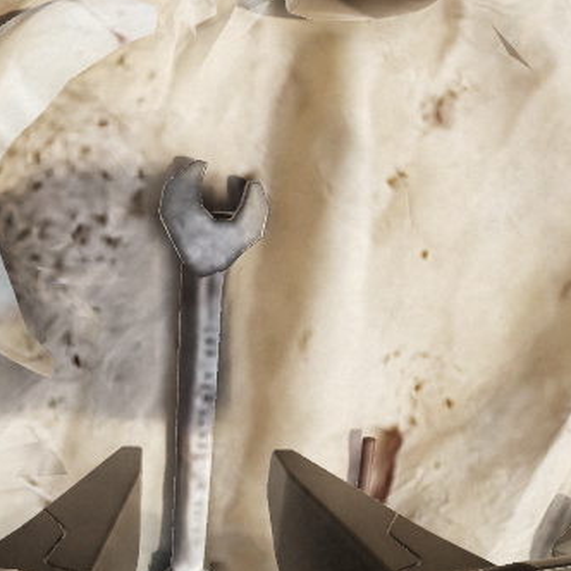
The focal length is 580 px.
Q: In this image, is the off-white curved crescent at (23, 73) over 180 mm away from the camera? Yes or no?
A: No
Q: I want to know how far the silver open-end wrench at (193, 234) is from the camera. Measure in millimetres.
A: 139 mm
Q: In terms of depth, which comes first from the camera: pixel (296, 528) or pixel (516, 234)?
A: Pixel (296, 528)
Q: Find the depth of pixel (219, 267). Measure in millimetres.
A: 142 mm
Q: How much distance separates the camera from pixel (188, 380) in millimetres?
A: 143 mm
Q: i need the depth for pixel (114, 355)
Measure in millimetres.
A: 142 mm
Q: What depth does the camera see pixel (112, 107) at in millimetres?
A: 136 mm
